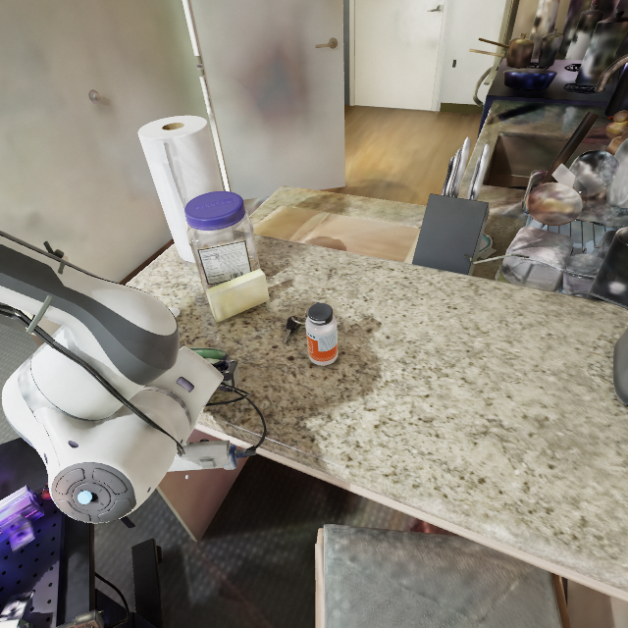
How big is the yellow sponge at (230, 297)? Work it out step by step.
Real size ≈ 11.8 cm
Edge pixels: (210, 306), (266, 284)
Size in the image = sqrt((266 - 210)^2 + (306 - 284)^2) = 60 px
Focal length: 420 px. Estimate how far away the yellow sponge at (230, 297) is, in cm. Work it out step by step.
Distance = focal length * real size / size in the image = 420 * 11.8 / 60 = 82.6 cm
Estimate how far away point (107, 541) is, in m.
1.451
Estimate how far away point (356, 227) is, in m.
1.210
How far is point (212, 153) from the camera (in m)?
0.850
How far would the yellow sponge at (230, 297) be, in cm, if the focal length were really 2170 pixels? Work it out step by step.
Distance = focal length * real size / size in the image = 2170 * 11.8 / 60 = 426.8 cm
